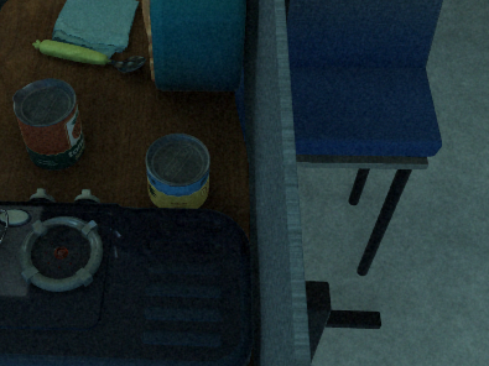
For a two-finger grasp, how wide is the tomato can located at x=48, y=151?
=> 2.5 inches.
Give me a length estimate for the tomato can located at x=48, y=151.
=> 4.1 inches.
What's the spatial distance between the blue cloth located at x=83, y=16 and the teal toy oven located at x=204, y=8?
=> 9.8 inches.
